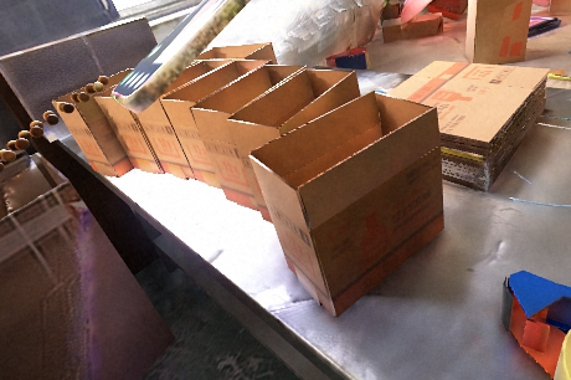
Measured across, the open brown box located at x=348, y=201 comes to 23.7 cm.
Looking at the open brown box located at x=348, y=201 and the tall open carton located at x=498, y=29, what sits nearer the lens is the open brown box.
